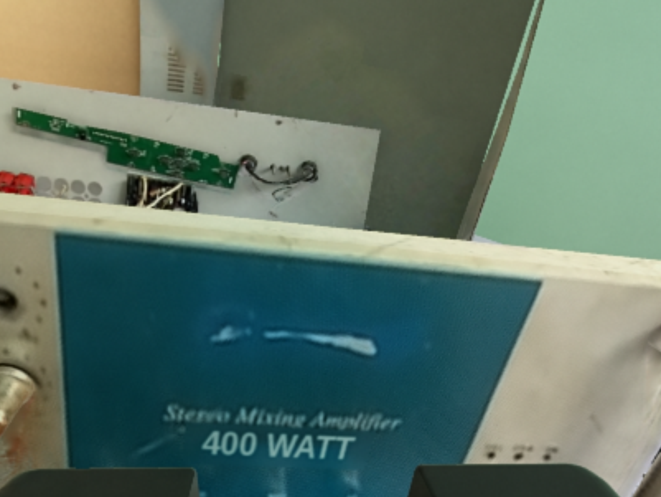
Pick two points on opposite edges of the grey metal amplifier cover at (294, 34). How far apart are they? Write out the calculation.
Real size ≈ 43.1 cm
Edge pixels: (140, 37), (535, 31)
Size in pixels = √((535 − 140)² + (37 − 31)²) = 395 px
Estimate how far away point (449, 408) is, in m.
0.156
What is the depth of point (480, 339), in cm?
14.5
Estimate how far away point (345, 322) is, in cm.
13.8
